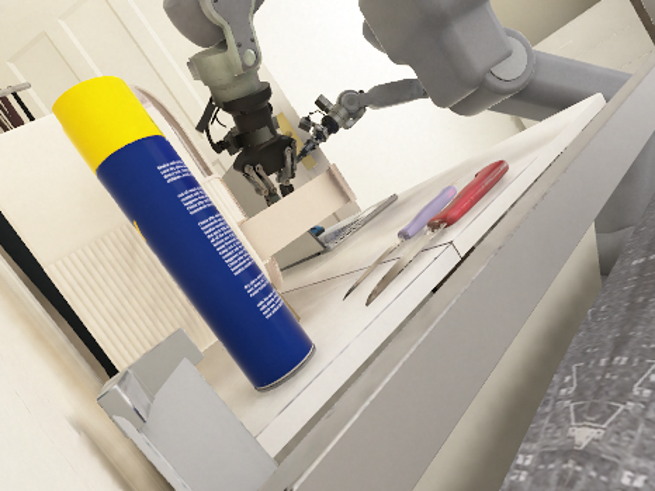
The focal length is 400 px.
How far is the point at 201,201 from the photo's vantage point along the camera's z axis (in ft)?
0.952

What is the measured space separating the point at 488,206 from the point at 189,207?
0.289m

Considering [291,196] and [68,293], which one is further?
[291,196]

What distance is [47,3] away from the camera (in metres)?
1.374

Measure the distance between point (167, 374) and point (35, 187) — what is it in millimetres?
237

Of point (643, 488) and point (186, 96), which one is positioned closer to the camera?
point (643, 488)

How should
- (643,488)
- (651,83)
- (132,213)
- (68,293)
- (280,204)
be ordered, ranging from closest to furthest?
1. (643,488)
2. (132,213)
3. (68,293)
4. (280,204)
5. (651,83)

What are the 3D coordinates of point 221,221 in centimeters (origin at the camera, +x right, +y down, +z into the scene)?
(-7.9, -1.8, 29.8)

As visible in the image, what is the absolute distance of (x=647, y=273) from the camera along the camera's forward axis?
13.82 inches

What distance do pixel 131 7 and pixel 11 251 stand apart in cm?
89.6

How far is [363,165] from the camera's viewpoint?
227.7cm

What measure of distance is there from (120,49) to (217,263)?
1.477 metres

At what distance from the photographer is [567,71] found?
0.957 metres

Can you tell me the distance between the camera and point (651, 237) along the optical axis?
0.400 m

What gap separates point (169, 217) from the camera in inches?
10.85

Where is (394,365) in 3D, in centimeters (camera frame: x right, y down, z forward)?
(4.3, 7.7, 26.1)

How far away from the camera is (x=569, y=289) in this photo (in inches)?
18.51
